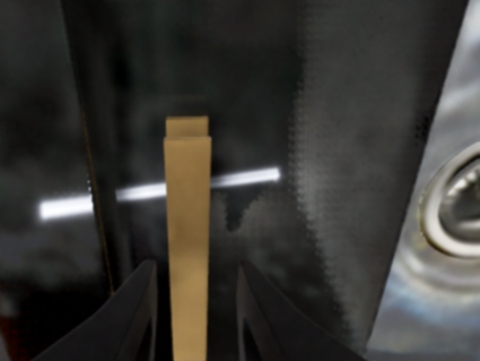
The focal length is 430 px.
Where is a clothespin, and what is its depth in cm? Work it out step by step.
Pixel: (190, 163)
Endpoints: (168, 239), (208, 239)
Apparent size = 208 − 168 = 40 px
Actual size ≈ 1.0 cm
Depth = focal length × actual size ÷ apparent size = 430 × 1.0 ÷ 40 = 10.8 cm
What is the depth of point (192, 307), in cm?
12.4
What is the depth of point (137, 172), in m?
0.117
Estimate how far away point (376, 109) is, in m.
0.107
